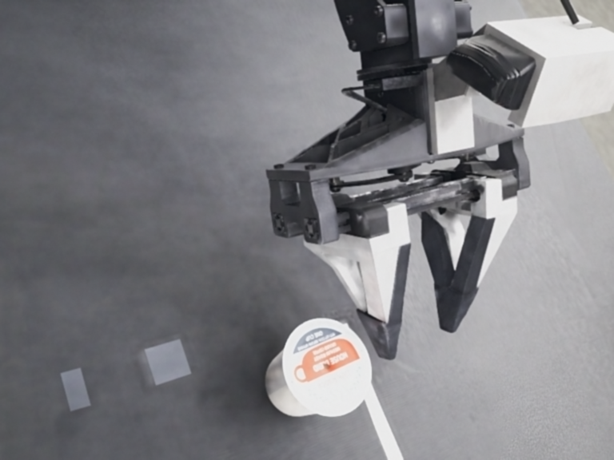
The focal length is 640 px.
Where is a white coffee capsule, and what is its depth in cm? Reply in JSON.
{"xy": [328, 376], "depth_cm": 33.0}
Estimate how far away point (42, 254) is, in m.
0.340
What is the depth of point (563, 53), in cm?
23.5
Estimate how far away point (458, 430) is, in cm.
40.1
